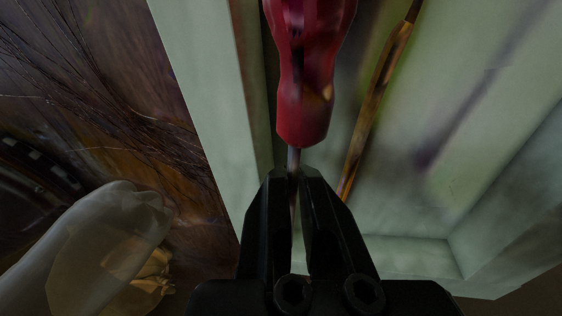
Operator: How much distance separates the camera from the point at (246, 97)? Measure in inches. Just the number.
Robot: 3.2
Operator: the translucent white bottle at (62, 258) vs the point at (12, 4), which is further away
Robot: translucent white bottle at (62, 258)
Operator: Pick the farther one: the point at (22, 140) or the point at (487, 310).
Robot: point at (487, 310)
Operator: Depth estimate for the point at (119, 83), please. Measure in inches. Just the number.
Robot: 7.2
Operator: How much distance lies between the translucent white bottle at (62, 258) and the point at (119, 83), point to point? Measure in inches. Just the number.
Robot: 7.3
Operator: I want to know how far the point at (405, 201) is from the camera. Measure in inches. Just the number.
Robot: 5.6
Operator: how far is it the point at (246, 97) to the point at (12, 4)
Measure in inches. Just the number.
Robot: 8.8
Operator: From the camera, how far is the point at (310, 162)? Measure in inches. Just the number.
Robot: 5.4
